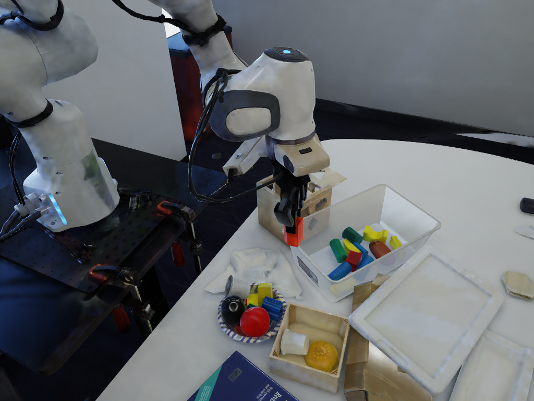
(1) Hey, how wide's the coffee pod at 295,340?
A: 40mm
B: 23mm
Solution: A
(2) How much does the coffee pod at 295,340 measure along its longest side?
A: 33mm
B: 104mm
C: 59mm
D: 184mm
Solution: C
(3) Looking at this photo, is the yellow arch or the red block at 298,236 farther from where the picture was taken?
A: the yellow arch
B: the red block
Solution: A
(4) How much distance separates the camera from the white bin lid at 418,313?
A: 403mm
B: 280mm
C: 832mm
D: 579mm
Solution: C
